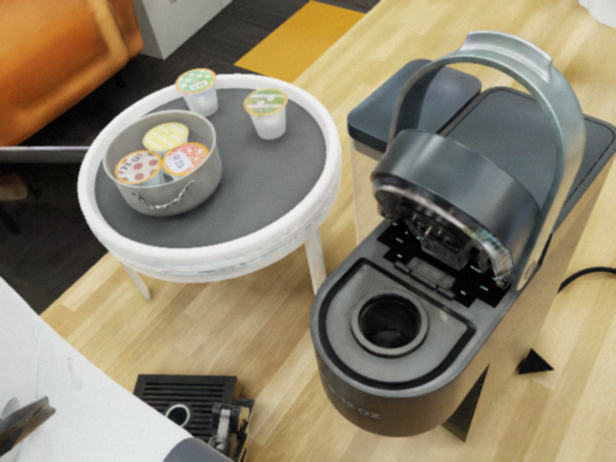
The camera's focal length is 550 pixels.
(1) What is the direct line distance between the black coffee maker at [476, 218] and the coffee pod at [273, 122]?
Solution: 36.4 centimetres
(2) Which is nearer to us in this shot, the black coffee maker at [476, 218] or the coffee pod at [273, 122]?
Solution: the black coffee maker
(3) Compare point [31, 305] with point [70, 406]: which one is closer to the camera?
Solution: point [70, 406]
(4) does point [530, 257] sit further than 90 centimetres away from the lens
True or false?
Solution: false
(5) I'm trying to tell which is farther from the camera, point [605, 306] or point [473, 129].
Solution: point [605, 306]
